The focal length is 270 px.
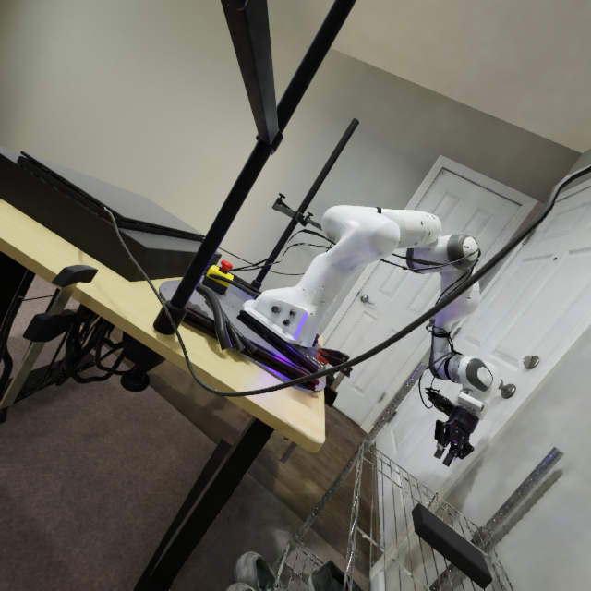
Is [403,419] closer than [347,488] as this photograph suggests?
No

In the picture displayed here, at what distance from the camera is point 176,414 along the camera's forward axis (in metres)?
1.295

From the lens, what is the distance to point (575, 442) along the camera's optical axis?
712mm

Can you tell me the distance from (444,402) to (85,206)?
116.0 centimetres

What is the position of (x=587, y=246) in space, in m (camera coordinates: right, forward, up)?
(1.271, 1.171, 0.215)

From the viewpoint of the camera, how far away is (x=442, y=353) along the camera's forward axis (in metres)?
0.947

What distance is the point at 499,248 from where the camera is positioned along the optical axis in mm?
1928

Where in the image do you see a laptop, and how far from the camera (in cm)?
(152,220), 67.9 cm

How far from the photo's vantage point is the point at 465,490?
94.9 cm

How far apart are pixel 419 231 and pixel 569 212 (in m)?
1.432

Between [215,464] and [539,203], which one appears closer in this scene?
[215,464]

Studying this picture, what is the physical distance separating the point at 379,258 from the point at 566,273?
1.136 m

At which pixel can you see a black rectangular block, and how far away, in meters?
(453, 542), 0.588 meters

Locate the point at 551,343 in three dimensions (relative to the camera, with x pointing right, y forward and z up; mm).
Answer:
(964, 1013, -182)

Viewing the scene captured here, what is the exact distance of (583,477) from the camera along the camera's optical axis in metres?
0.649

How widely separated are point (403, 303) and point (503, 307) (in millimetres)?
692

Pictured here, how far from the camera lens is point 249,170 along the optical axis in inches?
16.22

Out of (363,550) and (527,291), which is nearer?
(363,550)

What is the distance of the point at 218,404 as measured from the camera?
5.021 feet
